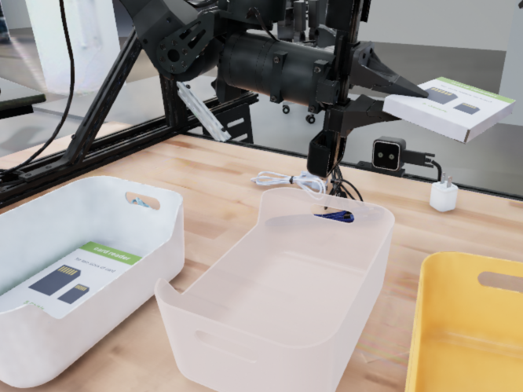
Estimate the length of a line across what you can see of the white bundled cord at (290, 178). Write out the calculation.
Actual size: about 10.1 cm
Edge pixels: (257, 174), (326, 183)
Size in pixels = sqrt((326 - 257)^2 + (183 - 174)^2) = 70 px
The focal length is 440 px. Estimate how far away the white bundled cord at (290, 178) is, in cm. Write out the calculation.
Depth = focal length * actual size / size in pixels = 440 * 10.1 / 70 = 63.5 cm
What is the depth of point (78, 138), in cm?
66.9
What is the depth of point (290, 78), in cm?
41.3
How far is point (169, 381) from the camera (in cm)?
33.5
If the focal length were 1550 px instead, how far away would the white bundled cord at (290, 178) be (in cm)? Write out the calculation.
Depth = focal length * actual size / size in pixels = 1550 * 10.1 / 70 = 223.6 cm
